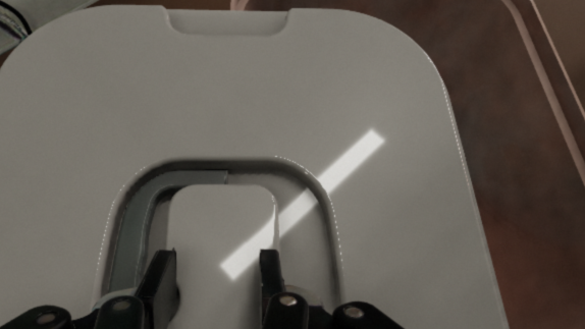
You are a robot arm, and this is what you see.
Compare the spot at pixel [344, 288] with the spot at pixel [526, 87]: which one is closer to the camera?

That's the spot at pixel [344, 288].

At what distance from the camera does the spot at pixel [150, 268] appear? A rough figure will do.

Roughly 14 centimeters.

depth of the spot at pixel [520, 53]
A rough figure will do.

I'd say 32 centimeters.

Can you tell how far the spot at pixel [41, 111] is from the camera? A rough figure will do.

Its depth is about 18 centimeters.

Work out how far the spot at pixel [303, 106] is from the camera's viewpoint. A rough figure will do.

Somewhere near 20 centimeters.

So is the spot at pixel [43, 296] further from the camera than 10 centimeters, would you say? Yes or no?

Yes.

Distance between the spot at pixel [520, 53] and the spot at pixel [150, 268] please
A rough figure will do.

31 centimeters

